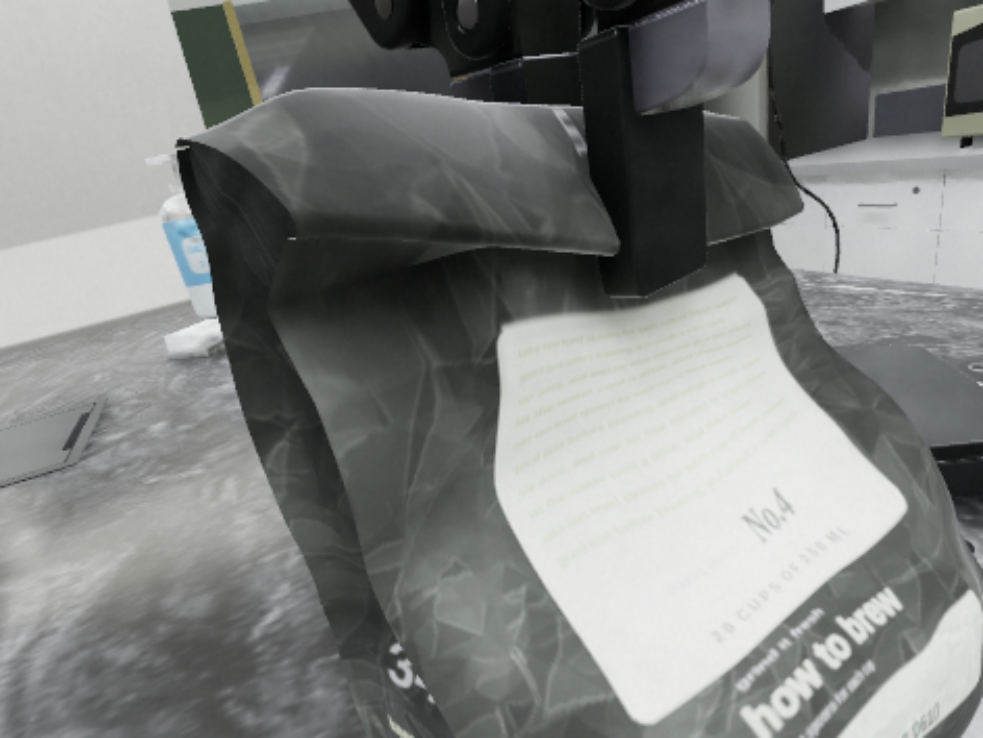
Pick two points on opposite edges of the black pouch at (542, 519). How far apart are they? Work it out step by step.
Physical size ≈ 12.9 cm
Opposite edges: (323, 604), (882, 388)
Size in pixels = sqrt((882 - 323)^2 + (604 - 388)^2) = 599 px
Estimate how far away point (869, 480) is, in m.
0.136
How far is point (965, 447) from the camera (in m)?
0.278
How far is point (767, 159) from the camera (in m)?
0.138
